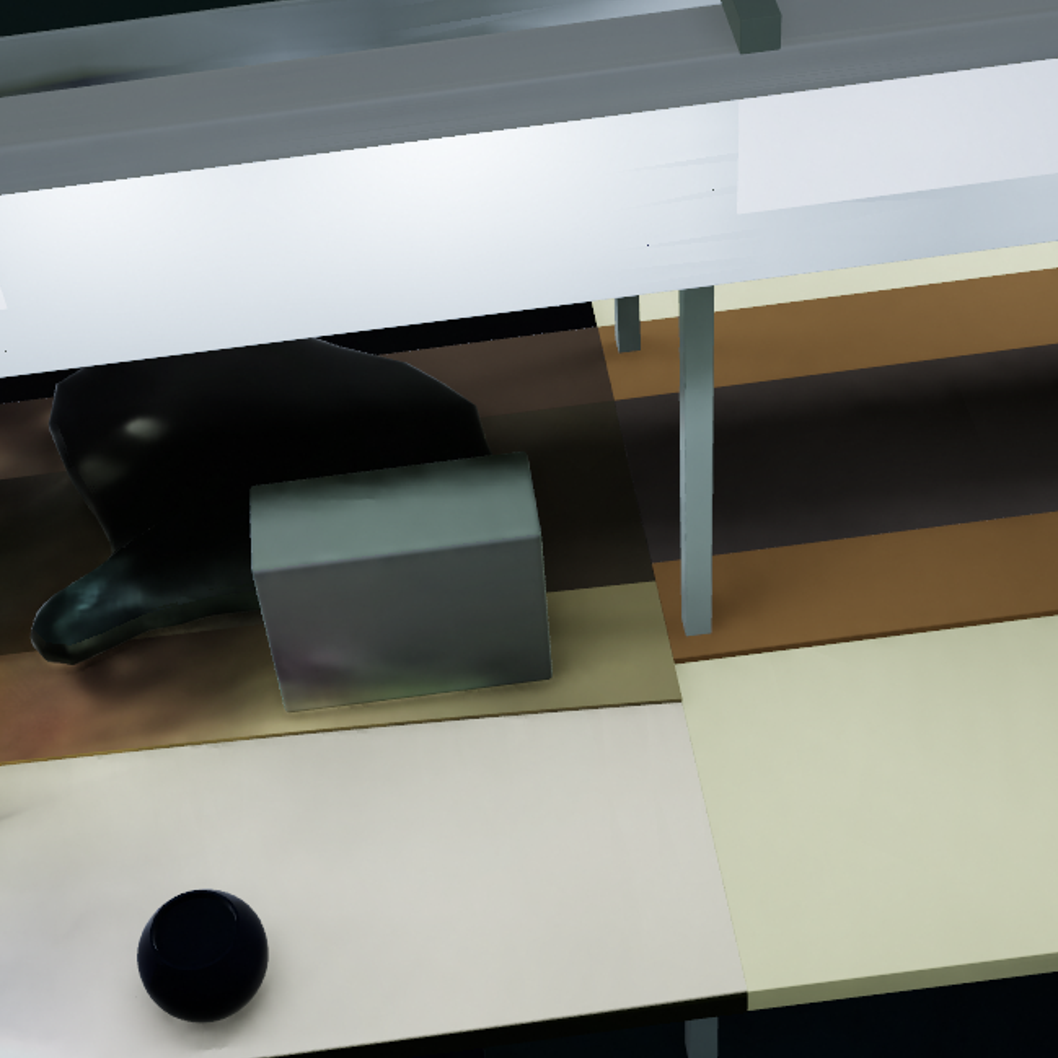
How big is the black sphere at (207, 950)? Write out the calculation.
True size ≈ 13.1 cm
Edges: (155, 1003), (250, 908)
Size in pixels = sqrt((250 - 155)^2 + (1003 - 908)^2) = 134 px
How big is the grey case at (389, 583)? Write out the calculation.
True size ≈ 30.8 cm
Edges: (259, 600), (544, 564)
Size in pixels = sqrt((544 - 259)^2 + (600 - 564)^2) = 287 px
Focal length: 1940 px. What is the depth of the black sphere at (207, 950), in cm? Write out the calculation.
Depth = focal length * true size / size in pixels = 1940 * 13.1 / 134 = 189.7 cm
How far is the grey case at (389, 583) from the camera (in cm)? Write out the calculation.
Depth = focal length * true size / size in pixels = 1940 * 30.8 / 287 = 208.2 cm
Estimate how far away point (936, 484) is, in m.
2.38
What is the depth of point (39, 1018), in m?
1.99
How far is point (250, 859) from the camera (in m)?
2.10
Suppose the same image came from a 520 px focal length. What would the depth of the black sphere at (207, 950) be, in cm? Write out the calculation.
Depth = focal length * true size / size in pixels = 520 * 13.1 / 134 = 50.8 cm
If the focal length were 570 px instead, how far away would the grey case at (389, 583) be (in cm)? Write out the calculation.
Depth = focal length * true size / size in pixels = 570 * 30.8 / 287 = 61.2 cm
